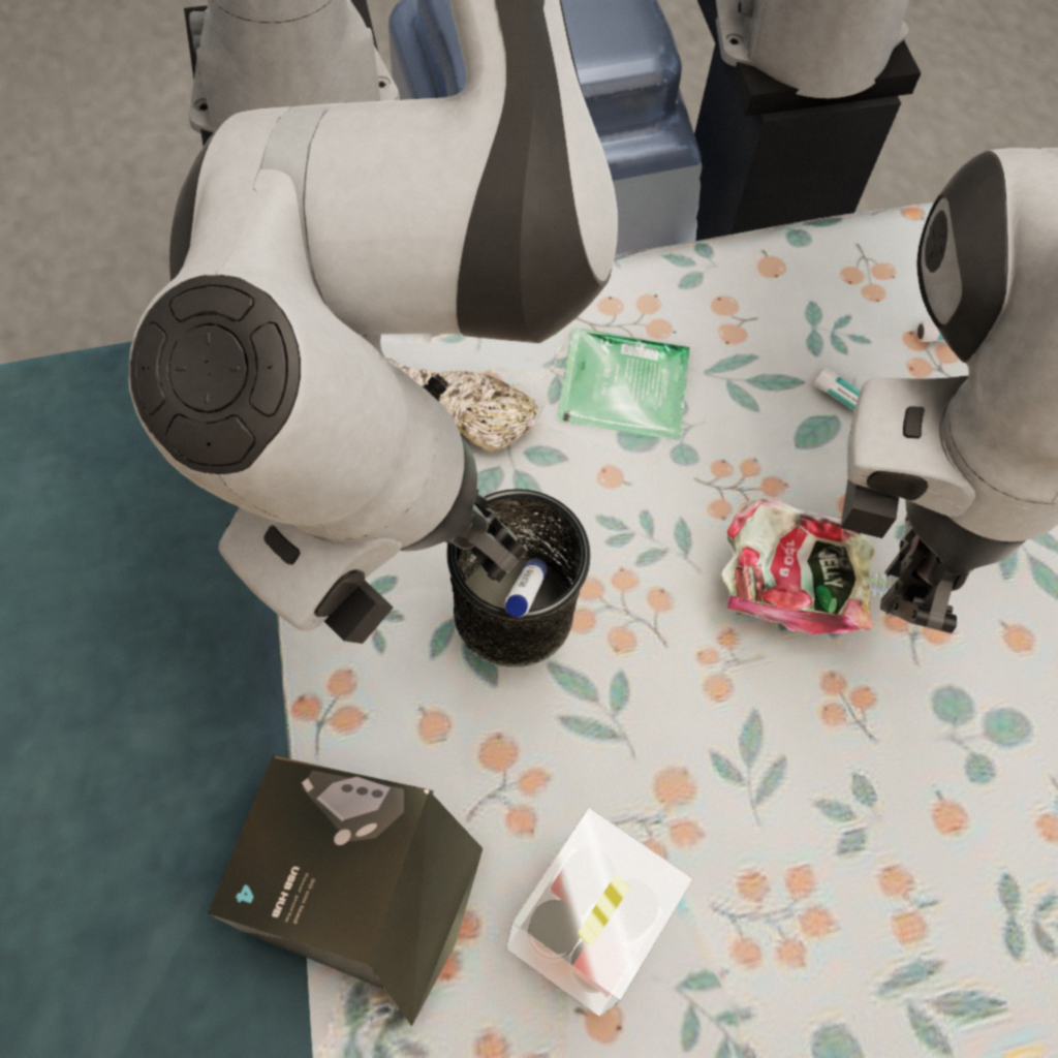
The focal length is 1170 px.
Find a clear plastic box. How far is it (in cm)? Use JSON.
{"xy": [557, 932], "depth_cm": 65.4}
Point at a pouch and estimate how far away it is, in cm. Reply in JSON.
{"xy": [764, 537], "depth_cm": 82.2}
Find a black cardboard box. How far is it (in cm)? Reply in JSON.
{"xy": [353, 887], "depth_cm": 67.2}
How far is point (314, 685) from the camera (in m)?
0.83
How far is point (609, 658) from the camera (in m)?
0.85
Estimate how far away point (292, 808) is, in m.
0.70
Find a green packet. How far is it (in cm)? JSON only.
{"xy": [639, 383], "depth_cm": 94.8}
